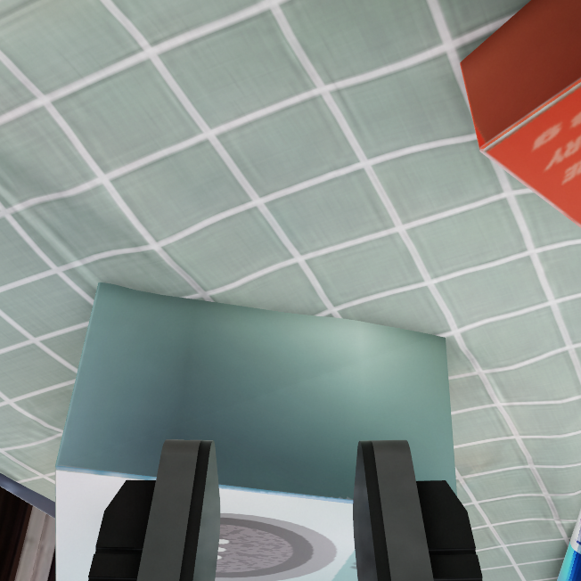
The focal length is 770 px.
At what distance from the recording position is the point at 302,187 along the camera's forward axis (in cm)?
30.9

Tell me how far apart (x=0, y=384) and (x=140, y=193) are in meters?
0.177

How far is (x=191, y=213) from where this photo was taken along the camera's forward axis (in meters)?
0.317

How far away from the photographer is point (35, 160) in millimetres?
299

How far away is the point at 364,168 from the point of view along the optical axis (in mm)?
301

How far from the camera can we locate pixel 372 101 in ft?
0.901

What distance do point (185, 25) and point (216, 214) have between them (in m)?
0.086

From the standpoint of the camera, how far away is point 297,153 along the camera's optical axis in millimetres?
296

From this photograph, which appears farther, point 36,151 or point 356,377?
point 356,377

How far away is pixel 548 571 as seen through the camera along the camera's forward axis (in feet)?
2.039

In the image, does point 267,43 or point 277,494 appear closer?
point 267,43

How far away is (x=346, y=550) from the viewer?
1.155ft

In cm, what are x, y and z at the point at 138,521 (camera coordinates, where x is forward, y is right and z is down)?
(10.2, -2.0, 3.0)

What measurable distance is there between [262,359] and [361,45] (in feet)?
0.493

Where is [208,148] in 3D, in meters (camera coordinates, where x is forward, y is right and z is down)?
(0.294, -0.031, -0.055)

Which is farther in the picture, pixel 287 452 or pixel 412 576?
pixel 287 452

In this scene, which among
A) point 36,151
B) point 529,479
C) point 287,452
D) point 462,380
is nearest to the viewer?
point 36,151

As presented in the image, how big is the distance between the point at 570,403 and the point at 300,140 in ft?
0.747

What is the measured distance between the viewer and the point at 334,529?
0.335m

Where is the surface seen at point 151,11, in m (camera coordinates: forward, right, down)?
(0.250, -0.046, -0.091)

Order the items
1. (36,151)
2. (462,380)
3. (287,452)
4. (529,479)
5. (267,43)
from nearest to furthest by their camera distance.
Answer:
1. (267,43)
2. (36,151)
3. (287,452)
4. (462,380)
5. (529,479)

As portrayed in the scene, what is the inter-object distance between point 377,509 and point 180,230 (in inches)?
9.34

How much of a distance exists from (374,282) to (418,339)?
42 mm
